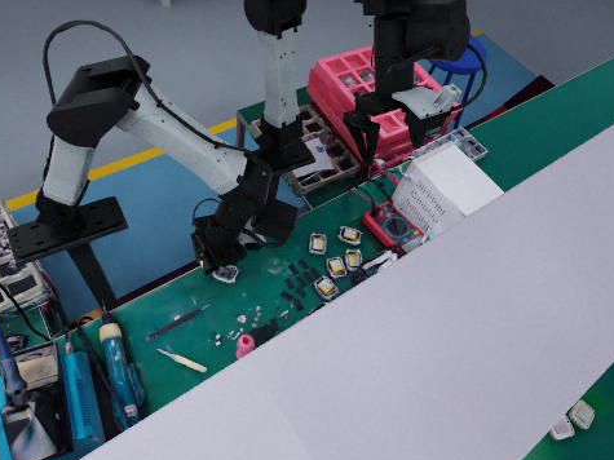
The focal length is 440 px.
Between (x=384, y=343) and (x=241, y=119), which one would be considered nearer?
(x=384, y=343)

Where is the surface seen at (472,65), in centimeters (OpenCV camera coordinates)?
(72.4, -72.3, 192.5)

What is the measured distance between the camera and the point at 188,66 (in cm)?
227.2

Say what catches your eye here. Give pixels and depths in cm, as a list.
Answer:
- blue soldering station (48, 411): 59.6 cm

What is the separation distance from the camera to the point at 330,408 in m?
0.38

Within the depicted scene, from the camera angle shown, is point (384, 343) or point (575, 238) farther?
point (575, 238)

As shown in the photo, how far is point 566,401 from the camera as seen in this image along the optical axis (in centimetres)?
42.3

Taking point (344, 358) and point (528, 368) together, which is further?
point (528, 368)

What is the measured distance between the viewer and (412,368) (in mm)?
413

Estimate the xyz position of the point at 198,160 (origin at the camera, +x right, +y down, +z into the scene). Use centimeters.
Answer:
(-15.2, -9.7, 60.7)

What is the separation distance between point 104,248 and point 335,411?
1516 millimetres

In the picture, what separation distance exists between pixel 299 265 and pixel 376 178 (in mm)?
323

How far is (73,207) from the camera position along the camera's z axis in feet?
2.43

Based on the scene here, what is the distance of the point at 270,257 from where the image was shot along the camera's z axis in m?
0.93

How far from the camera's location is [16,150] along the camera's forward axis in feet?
5.99

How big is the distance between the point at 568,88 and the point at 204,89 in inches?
62.57

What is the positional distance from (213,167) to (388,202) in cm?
51.5

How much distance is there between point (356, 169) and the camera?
1.37 meters
